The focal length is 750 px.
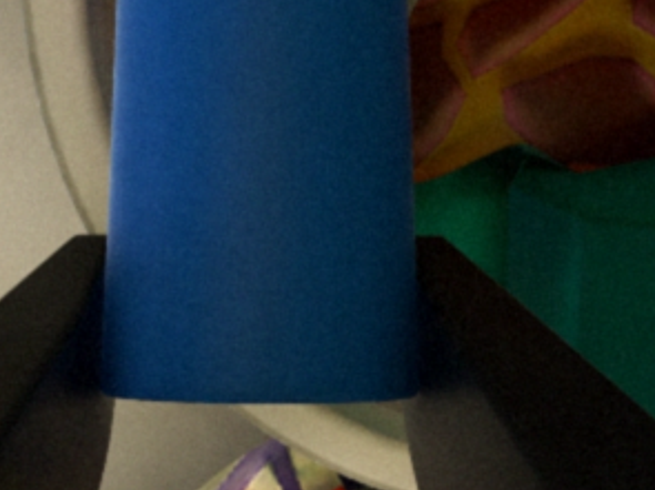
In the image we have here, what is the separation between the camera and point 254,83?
6.0 cm

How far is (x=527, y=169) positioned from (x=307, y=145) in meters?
0.057

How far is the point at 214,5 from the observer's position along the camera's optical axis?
0.061 meters

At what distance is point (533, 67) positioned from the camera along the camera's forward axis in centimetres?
9.9

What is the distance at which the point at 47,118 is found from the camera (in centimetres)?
9.5

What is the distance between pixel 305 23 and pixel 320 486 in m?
0.095

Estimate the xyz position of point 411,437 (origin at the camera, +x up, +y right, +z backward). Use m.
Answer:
(-0.018, 0.008, -0.073)

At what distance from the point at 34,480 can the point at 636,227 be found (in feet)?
0.228

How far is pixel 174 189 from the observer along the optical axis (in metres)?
0.060

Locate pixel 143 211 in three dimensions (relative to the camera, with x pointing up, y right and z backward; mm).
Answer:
(3, -16, -61)

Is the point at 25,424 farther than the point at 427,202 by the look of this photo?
No

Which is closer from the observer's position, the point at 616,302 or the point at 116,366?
the point at 116,366

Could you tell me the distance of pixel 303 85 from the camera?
0.061 meters

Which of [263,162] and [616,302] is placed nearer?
[263,162]

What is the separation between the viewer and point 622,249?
0.091 m

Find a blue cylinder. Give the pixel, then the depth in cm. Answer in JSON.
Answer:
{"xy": [214, 222], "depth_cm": 5.9}

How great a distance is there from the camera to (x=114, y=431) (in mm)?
171

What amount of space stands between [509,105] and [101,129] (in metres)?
0.054
